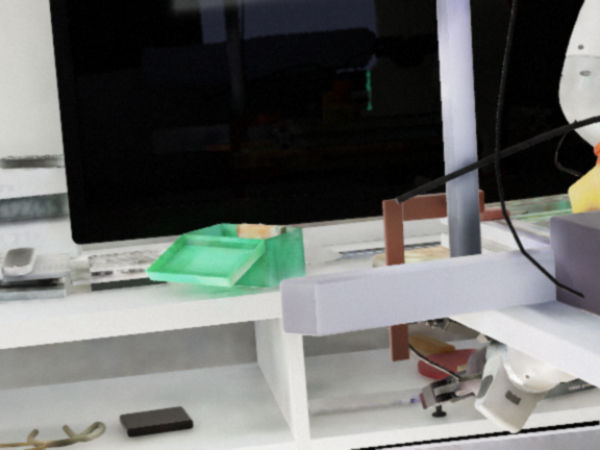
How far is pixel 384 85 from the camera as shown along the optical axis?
7.878ft

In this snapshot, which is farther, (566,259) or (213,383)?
(213,383)

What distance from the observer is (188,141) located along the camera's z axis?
237.2cm

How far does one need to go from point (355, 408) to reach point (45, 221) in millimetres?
526

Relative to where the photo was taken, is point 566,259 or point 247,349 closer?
point 566,259

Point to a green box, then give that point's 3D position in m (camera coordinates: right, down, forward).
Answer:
(264, 261), at (-0.046, 0.047, 2.173)

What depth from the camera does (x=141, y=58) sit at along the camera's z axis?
2350mm

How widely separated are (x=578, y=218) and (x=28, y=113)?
1.307m

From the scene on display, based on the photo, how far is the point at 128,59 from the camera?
2348 millimetres

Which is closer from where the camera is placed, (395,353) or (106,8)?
(395,353)

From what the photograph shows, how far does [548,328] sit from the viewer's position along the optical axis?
135.4cm

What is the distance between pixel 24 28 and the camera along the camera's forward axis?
2534 millimetres

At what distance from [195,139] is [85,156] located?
0.500 ft

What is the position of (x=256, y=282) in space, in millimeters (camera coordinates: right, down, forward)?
(-55, 74, 2187)

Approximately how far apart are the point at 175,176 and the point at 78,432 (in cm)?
37.5

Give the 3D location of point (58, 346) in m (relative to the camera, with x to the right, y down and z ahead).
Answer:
(-0.364, 0.183, 2.586)

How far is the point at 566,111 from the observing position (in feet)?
6.771

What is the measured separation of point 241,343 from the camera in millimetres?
2623

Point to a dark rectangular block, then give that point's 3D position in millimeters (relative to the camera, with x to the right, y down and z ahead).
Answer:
(134, 423), at (-221, 266, 2291)
